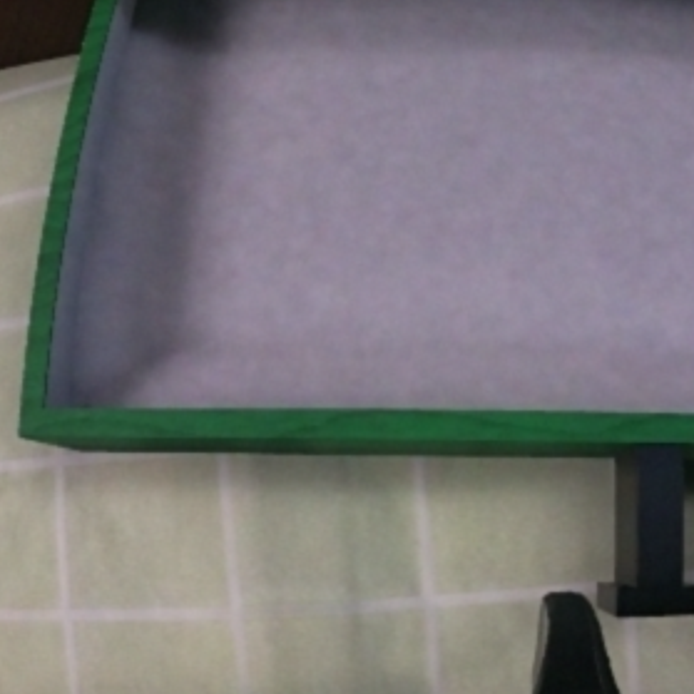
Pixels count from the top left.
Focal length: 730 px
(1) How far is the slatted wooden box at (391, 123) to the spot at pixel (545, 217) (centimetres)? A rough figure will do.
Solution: 5
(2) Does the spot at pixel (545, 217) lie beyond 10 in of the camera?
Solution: No
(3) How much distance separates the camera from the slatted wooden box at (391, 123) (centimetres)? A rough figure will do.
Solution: 18
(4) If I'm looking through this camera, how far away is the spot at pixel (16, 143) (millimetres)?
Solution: 205
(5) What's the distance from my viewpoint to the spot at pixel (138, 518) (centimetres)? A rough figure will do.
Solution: 17
